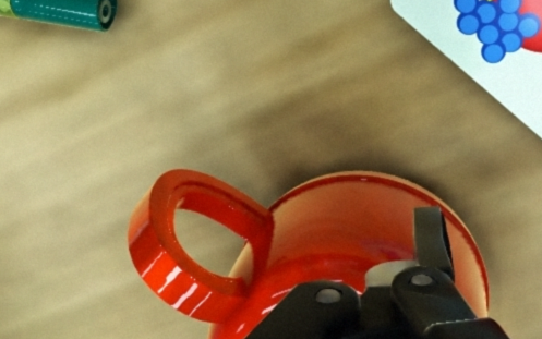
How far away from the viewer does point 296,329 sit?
0.356ft

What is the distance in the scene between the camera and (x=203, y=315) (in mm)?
209

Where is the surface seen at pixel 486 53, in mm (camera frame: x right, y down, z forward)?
(80, -43, 228)

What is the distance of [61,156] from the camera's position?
30.4cm

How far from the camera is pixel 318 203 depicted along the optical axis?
240 millimetres

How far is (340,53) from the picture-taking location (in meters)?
0.256

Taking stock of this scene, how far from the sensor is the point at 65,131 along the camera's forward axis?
299mm

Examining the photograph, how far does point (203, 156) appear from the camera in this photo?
0.939 feet

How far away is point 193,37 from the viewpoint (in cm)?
27.0

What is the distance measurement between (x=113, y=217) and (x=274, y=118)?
0.092m

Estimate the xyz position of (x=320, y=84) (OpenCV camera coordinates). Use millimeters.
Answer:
(21, -35, 262)

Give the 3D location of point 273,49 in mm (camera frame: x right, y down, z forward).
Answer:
(1, -49, 263)

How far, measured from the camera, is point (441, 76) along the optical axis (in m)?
0.249
